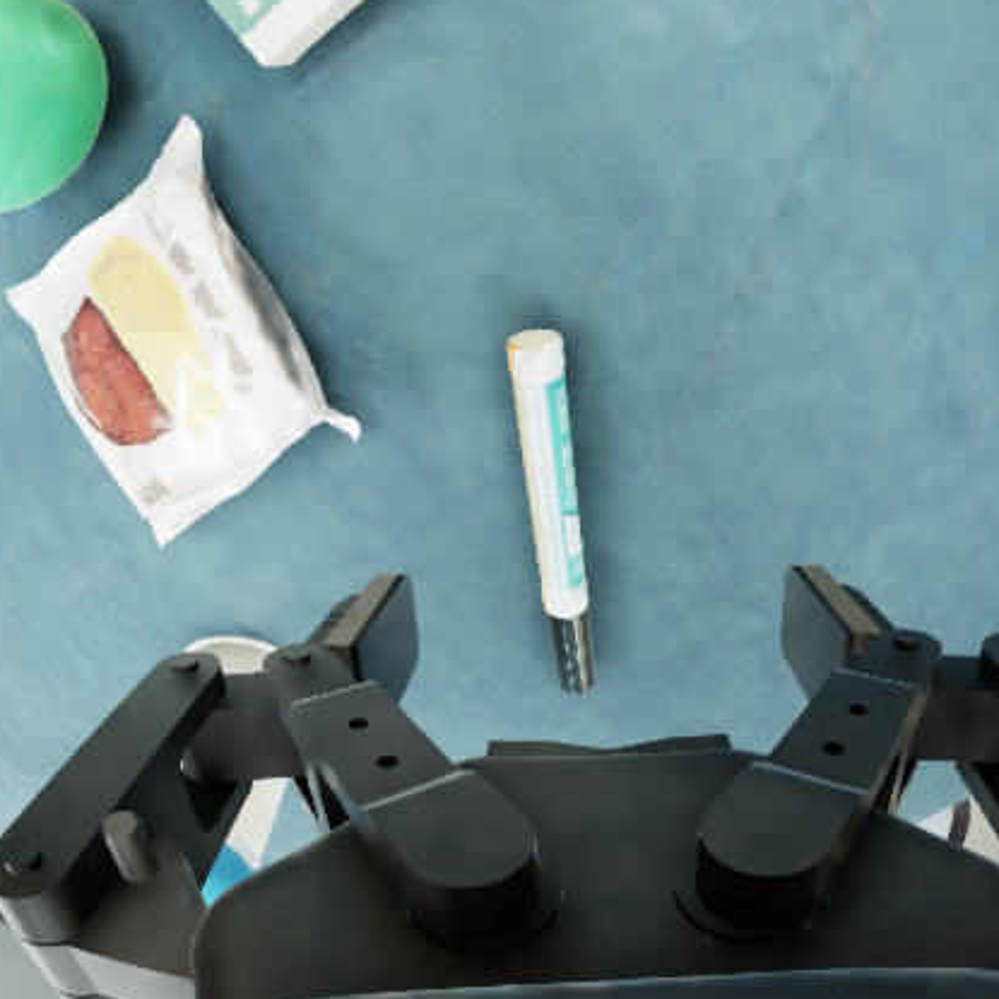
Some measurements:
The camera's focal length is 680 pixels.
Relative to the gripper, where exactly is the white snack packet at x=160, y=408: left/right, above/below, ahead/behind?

The white snack packet is 12.9 centimeters to the left, 4.1 centimeters up and 3.5 centimeters forward.

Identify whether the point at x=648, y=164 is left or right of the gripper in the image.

Right, I think.

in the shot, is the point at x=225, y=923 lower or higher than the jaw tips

The point at x=225, y=923 is lower in the shot.

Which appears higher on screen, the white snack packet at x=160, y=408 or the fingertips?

The white snack packet at x=160, y=408 is higher in the picture.

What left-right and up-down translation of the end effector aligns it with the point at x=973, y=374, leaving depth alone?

13.3 centimeters to the right and 4.6 centimeters up to line up with the point at x=973, y=374.

